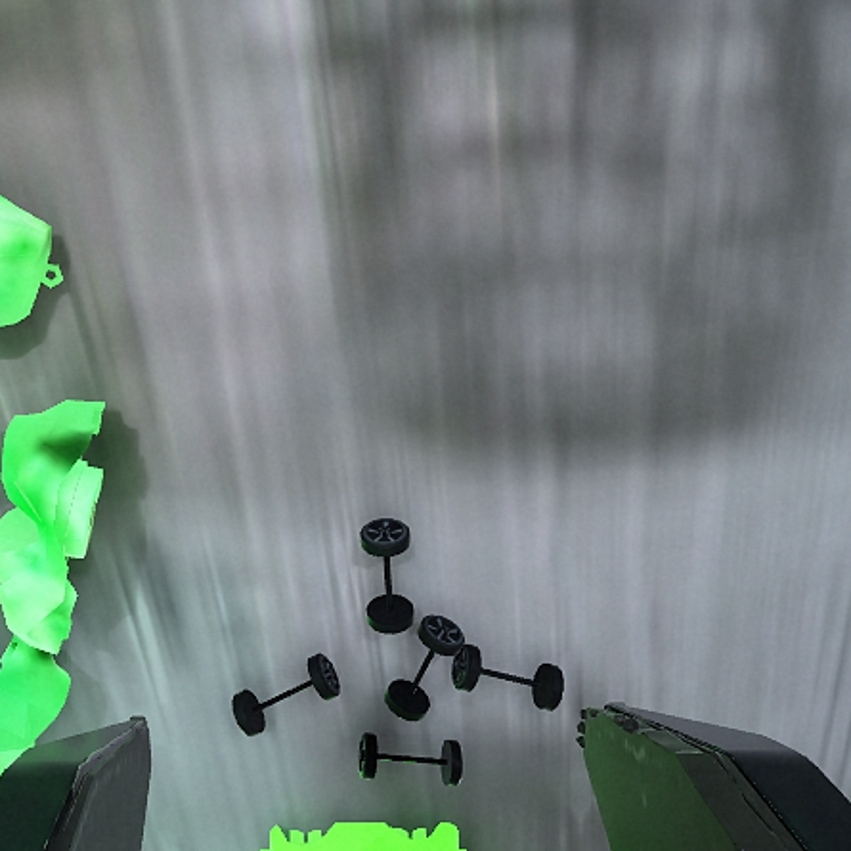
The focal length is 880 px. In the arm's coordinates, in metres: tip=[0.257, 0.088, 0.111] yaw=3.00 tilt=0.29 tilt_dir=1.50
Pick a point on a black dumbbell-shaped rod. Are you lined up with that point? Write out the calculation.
Black dumbbell-shaped rod: at (396, 614)
Going straight down, the gripper lands at: (328, 361)
Offset right in the image ≈ 0.018 m
Offset up in the image ≈ -0.067 m
Image right, in the arm's axes = (cos(yaw), sin(yaw)) = (cos(3.00), sin(3.00)) = (-0.990, 0.141)
Image up, in the arm's axes = (-sin(yaw), cos(yaw)) = (-0.141, -0.990)
Move = offset right × image right + offset up × image up = 0.018 × (-0.990, 0.141) + (-0.067) × (-0.141, -0.990) = (-0.008, 0.069) m
New position = tip + move = (0.257, 0.088) + (-0.008, 0.069) = (0.249, 0.157) m
Length of the move = √((-0.008)² + 0.069²) = 0.069 m
Lined up (within 0.02 m)? 0.069 ≥ 0.02, so no
